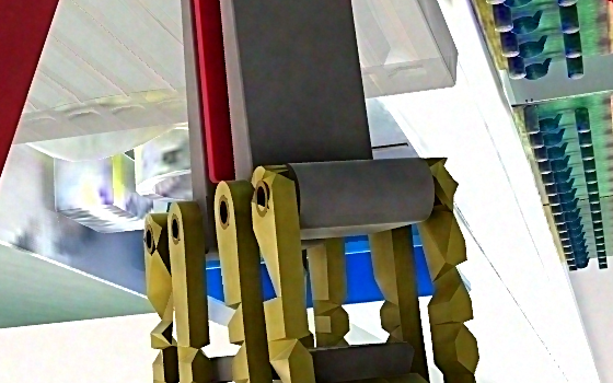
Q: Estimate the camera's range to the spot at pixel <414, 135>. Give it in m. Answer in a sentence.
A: Measured from the camera, the spot at pixel <414, 135> is 0.650 m away.
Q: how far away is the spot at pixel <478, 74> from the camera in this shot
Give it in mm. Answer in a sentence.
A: Seen from the camera, the spot at pixel <478, 74> lies at a depth of 571 mm.
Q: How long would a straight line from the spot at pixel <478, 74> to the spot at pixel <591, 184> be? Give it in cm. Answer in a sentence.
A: Measured point to point, the spot at pixel <478, 74> and the spot at pixel <591, 184> are 24.8 cm apart.
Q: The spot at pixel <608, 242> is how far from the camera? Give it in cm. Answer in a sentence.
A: Looking through the camera, the spot at pixel <608, 242> is about 104.2 cm away.
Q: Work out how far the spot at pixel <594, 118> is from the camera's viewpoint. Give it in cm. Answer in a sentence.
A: From where the picture was taken, the spot at pixel <594, 118> is about 67.7 cm away.
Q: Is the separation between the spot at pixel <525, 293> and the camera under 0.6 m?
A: no
